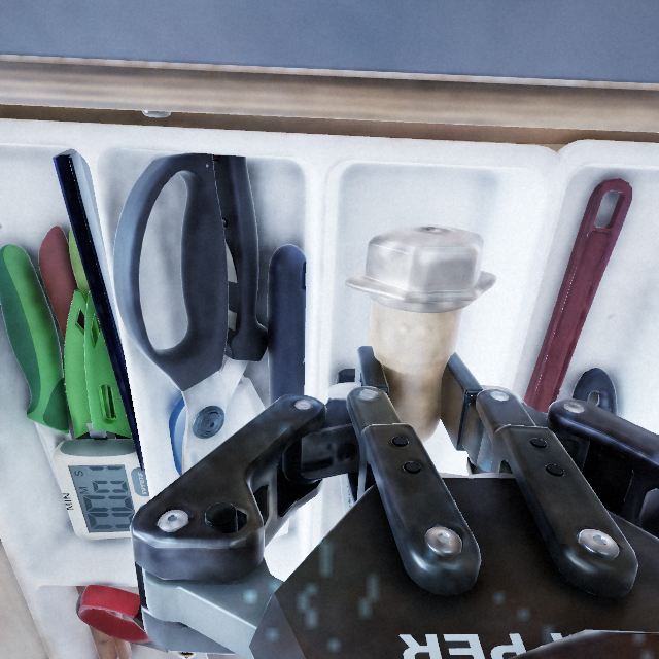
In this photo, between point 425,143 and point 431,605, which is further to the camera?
point 425,143

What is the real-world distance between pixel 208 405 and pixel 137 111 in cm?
14.1

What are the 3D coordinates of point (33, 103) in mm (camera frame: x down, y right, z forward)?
(-68, -89, 136)

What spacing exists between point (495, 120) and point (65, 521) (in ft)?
1.19

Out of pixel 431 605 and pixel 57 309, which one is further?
pixel 57 309

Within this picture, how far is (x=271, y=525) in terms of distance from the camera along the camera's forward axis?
108 millimetres

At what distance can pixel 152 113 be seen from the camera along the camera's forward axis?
143 millimetres

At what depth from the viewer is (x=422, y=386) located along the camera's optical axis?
150 millimetres

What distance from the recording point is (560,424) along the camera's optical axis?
0.12 metres

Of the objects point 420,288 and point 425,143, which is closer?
point 420,288

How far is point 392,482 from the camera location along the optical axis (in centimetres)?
8.5

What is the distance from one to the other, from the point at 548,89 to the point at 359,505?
13.0 cm

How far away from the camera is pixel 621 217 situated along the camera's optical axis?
224mm

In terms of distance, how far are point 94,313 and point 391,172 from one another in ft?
0.56

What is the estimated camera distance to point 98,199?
186 mm

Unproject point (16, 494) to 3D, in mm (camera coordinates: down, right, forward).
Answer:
(101, -191, 275)

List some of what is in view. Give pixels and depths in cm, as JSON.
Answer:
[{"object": "dark handled utensil", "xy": [292, 347], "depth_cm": 23.6}, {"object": "green paring knife", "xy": [35, 354], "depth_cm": 25.0}, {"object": "dark red handled spatula", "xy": [585, 261], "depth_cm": 23.6}, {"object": "ice pick", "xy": [409, 319], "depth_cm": 13.7}]

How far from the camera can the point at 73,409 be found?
27.2 cm
